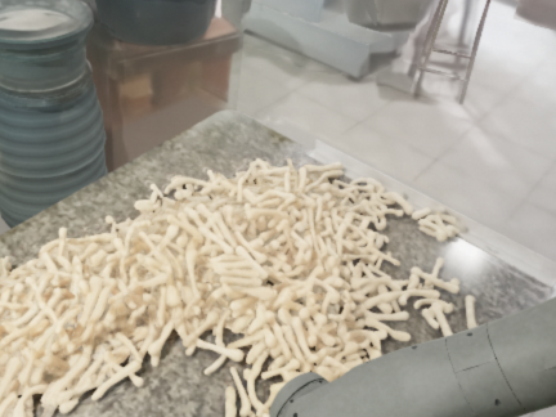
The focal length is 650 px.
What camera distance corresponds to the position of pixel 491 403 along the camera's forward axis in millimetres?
568

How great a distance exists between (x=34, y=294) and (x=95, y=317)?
0.11 meters

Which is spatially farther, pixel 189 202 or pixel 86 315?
pixel 189 202

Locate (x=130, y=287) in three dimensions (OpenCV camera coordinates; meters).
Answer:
(-0.243, 0.131, 1.057)

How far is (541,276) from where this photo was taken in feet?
4.29

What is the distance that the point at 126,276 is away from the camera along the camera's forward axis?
1103 millimetres

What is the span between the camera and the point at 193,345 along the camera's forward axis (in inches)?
41.66

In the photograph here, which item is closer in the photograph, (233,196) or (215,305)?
(215,305)

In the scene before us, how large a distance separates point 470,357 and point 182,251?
2.116 ft

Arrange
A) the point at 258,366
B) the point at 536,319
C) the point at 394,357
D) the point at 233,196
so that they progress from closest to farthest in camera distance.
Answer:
the point at 536,319 → the point at 394,357 → the point at 258,366 → the point at 233,196

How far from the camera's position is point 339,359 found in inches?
41.81

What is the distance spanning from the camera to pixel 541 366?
0.55 m

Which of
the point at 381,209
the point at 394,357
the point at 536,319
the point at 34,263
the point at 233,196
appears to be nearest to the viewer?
the point at 536,319

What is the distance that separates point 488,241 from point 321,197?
1.165 ft

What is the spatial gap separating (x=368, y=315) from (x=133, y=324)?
0.41 meters

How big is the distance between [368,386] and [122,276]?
0.61 metres

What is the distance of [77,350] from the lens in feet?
3.27

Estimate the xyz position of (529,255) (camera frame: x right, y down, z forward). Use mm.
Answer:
(495, 92, 1315)

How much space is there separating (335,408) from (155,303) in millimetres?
537

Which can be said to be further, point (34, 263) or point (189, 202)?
point (189, 202)

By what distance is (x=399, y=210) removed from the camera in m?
1.39

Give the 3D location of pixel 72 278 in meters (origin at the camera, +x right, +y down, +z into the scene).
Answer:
(-0.344, 0.118, 1.066)

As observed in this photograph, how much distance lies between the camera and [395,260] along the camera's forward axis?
1275 millimetres
